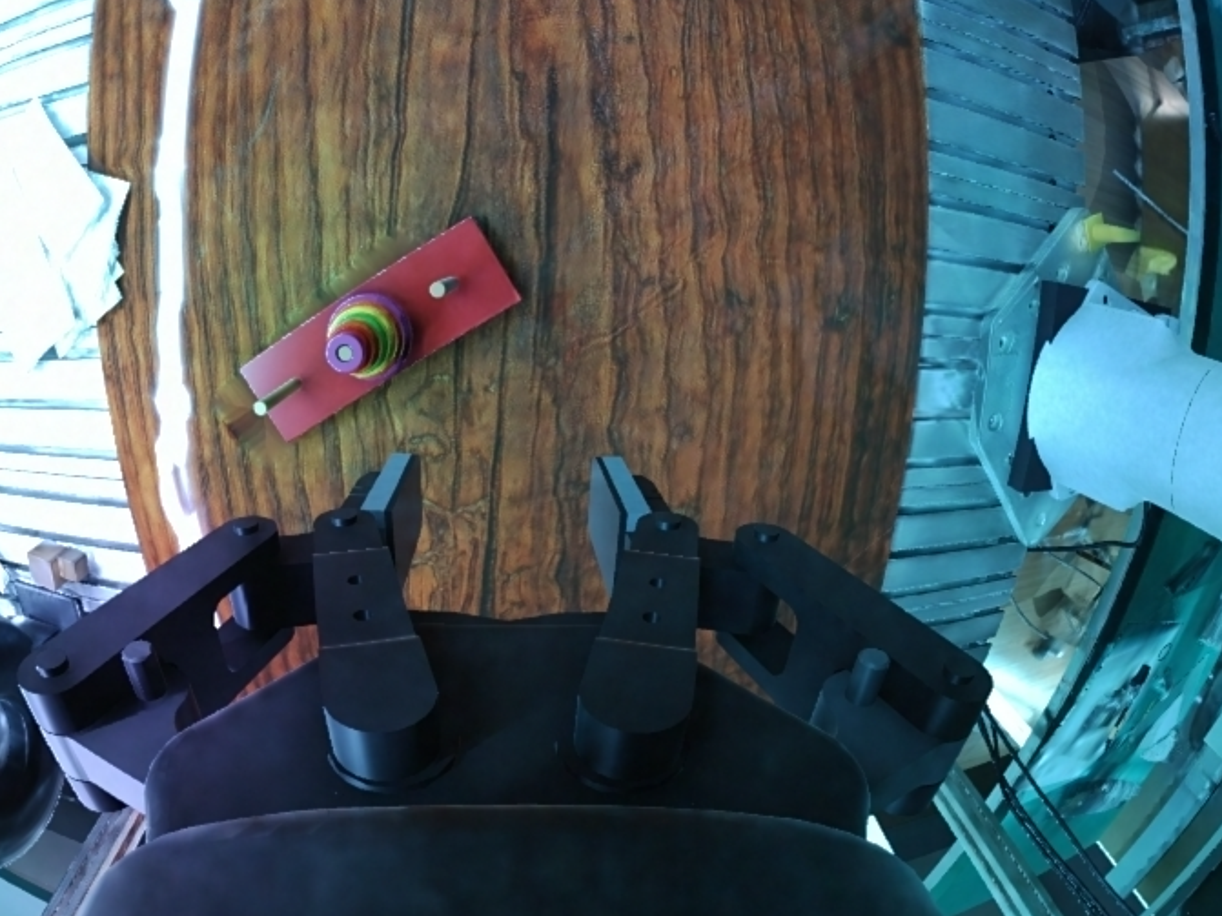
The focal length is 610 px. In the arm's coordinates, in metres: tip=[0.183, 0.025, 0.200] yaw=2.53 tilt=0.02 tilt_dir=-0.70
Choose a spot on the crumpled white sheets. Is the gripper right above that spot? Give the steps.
Crumpled white sheets: pixel (37, 150)
Where the gripper would land: (512, 344)
Offset right in the picture ≈ -0.353 m
Offset up in the picture ≈ 0.152 m
Picture right, in the arm's axes = (cos(yaw), sin(yaw)) = (cos(2.53), sin(2.53)) = (-0.819, 0.574)
Picture up, in the arm's axes = (-sin(yaw), cos(yaw)) = (-0.574, -0.819)
Move = offset right * picture right + offset up * picture up = -0.353 * (-0.819, 0.574) + 0.152 * (-0.574, -0.819) = (0.202, -0.327) m
New position = tip + move = (0.183, 0.025) + (0.202, -0.327) = (0.385, -0.302) m
Distance to move = sqrt(0.202^2 + (-0.327)^2) = 0.384 m
Lined up (within 0.02 m)? 0.384 >= 0.02, so no
